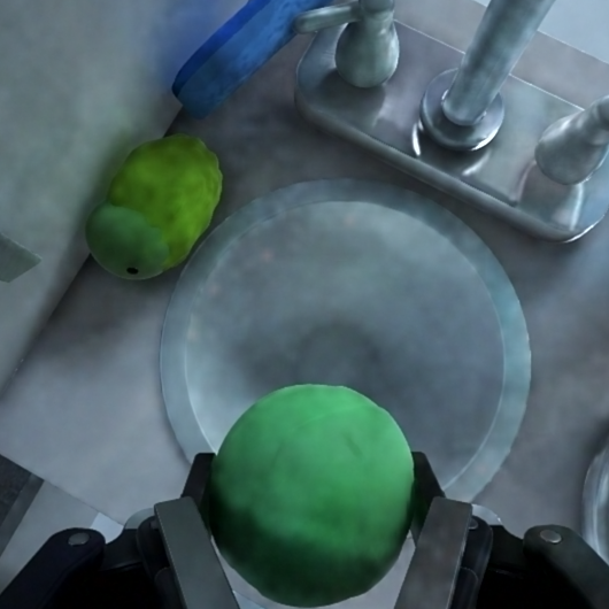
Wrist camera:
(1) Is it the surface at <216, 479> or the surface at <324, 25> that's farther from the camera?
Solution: the surface at <324, 25>
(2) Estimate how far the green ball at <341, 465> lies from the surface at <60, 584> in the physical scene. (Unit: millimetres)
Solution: around 72 millimetres
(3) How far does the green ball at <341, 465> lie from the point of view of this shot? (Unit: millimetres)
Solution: around 165 millimetres
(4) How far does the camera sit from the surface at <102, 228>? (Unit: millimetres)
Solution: around 253 millimetres
